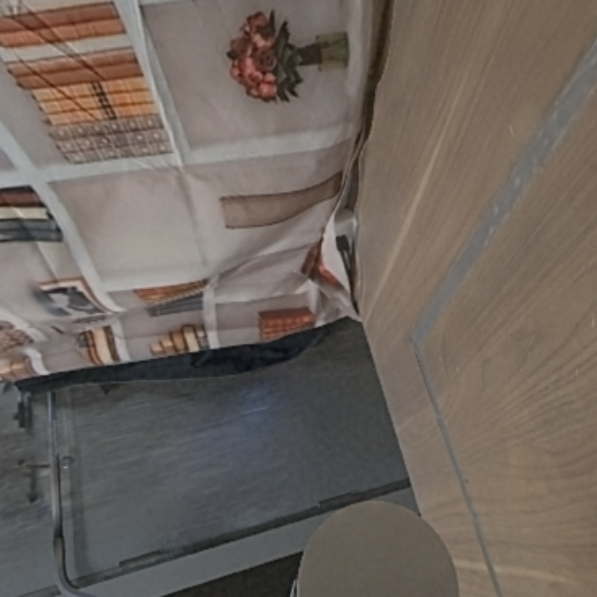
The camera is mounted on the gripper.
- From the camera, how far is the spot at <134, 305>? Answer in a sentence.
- Looking through the camera, the spot at <134, 305> is about 85.9 cm away.
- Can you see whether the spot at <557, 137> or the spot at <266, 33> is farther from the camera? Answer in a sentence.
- Between the spot at <557, 137> and the spot at <266, 33>, the more distant from the lens is the spot at <266, 33>.
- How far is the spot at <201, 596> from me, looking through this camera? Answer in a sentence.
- The camera sees the spot at <201, 596> at a depth of 174.9 cm.
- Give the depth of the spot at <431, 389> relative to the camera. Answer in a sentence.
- In camera coordinates, the spot at <431, 389> has a depth of 60.9 cm.
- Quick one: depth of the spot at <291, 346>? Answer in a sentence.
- The spot at <291, 346> sits 200.5 cm from the camera.
